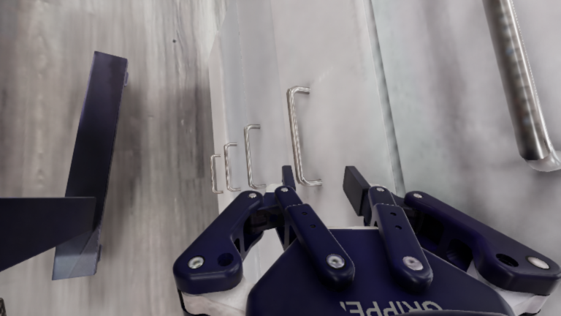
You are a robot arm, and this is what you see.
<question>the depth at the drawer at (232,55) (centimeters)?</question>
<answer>48.1 centimeters or so.</answer>
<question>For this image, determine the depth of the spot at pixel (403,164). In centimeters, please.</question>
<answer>Roughly 14.6 centimeters.</answer>
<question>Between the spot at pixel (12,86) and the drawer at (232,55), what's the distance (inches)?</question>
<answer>Roughly 23.1 inches.</answer>
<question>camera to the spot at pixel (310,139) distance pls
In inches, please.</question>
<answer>Looks like 9.1 inches.</answer>
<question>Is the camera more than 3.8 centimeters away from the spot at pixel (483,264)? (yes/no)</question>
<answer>yes</answer>
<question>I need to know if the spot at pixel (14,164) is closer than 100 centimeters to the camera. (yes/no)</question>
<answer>yes</answer>
